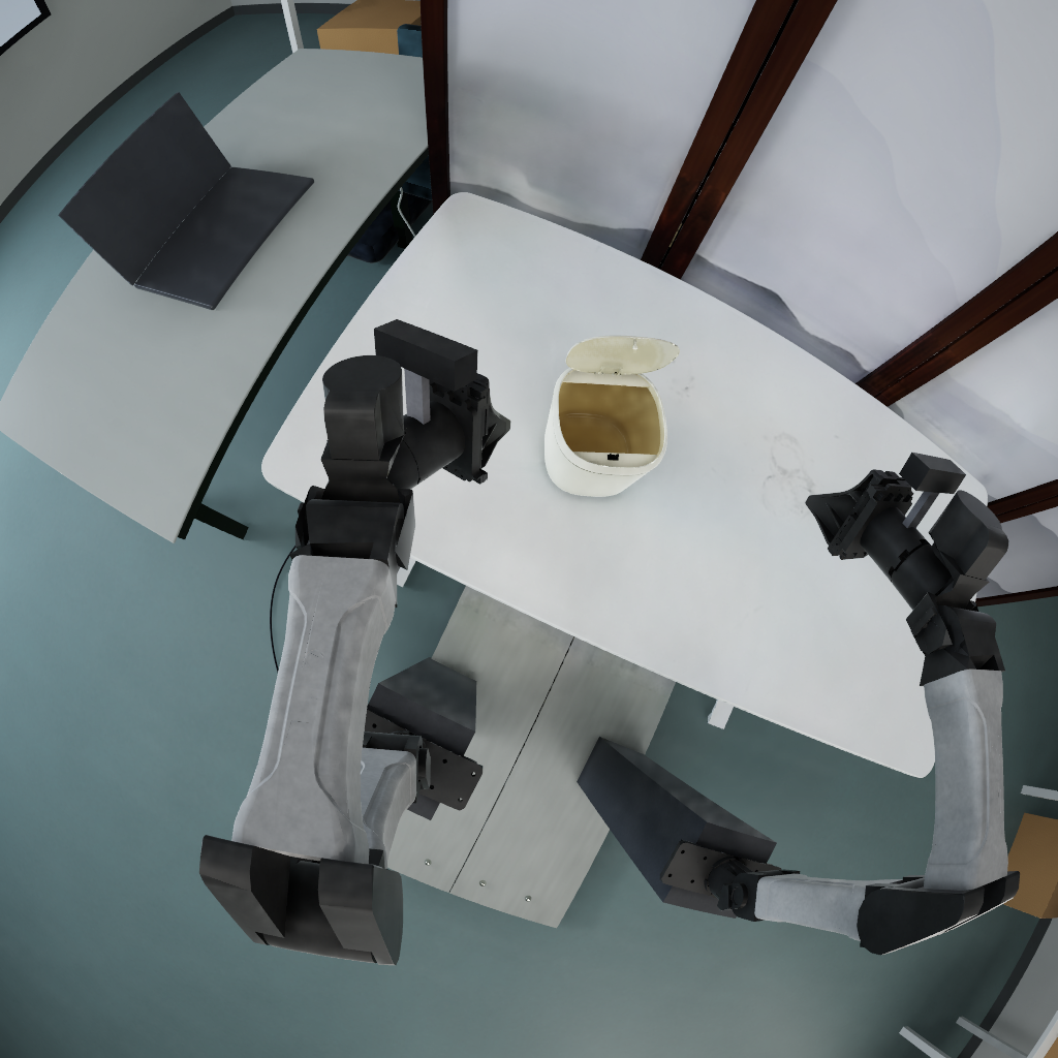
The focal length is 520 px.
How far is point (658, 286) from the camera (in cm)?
78.9
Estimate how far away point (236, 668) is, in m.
1.26
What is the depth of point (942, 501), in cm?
77.6
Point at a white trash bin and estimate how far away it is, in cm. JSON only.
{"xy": [608, 398], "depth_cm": 67.6}
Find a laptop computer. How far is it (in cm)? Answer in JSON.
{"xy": [178, 151], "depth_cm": 61.5}
